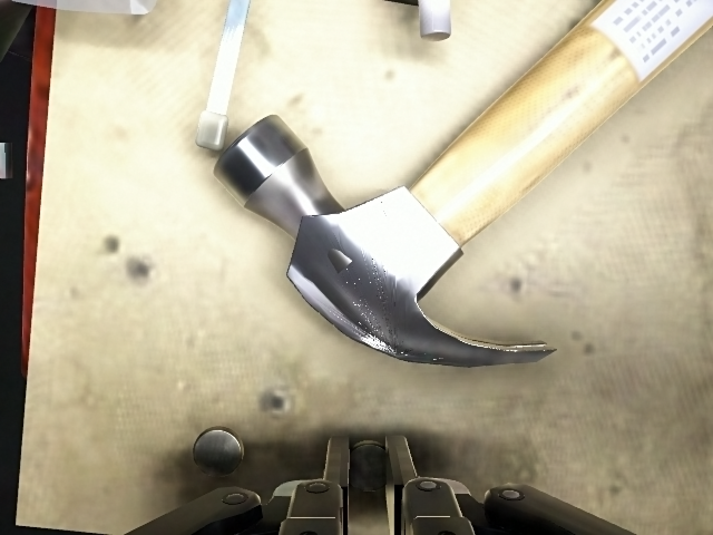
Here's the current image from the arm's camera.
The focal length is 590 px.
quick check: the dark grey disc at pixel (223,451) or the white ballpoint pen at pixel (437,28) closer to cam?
The white ballpoint pen.
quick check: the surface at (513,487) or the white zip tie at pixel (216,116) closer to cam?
The surface at (513,487).
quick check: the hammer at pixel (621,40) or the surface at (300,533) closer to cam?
The surface at (300,533).
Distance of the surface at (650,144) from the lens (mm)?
179 millimeters.
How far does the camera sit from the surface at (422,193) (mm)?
162 millimeters.
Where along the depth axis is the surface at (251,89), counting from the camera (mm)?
178 millimeters.
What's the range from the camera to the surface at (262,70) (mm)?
178 millimeters.
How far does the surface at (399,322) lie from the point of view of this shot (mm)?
163 millimeters.
